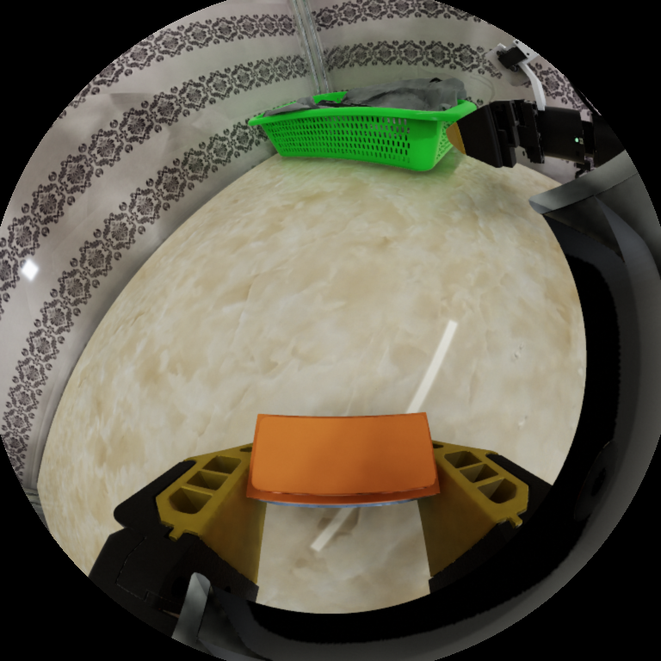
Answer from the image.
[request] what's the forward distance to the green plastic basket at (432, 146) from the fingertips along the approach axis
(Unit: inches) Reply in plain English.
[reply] Counting only the direction the gripper points, the green plastic basket at (432, 146) is ahead of the jaw tips by 8.9 inches.
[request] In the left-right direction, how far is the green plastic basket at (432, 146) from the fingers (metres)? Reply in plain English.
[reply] With respect to the gripper tips, the lateral displacement of the green plastic basket at (432, 146) is 0.129 metres to the right.
